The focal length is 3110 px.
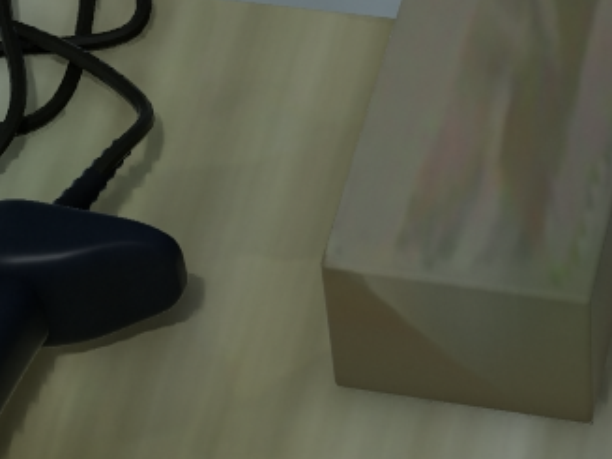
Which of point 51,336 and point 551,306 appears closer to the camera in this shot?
point 551,306

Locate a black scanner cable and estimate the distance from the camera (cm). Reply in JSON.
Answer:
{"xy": [14, 124], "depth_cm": 101.6}

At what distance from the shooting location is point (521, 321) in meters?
0.90

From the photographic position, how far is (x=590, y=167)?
0.92 m

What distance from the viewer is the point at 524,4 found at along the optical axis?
3.169 feet

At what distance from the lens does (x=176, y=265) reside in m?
0.95

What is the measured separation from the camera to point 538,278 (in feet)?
2.94

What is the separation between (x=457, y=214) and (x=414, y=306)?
0.098 ft

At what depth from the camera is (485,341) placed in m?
0.92

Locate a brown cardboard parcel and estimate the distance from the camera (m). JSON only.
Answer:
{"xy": [538, 62], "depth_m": 0.950}

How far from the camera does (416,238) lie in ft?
2.98

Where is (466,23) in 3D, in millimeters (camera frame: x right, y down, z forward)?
(50, -64, 963)

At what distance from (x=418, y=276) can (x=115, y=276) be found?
10.1 centimetres

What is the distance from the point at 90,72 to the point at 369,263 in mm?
170

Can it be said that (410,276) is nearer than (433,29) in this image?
Yes

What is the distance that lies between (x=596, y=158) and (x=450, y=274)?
6.1 cm

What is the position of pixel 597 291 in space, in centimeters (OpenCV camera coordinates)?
(8.5, 1.8, 90.4)

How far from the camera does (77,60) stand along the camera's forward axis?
103.6 centimetres
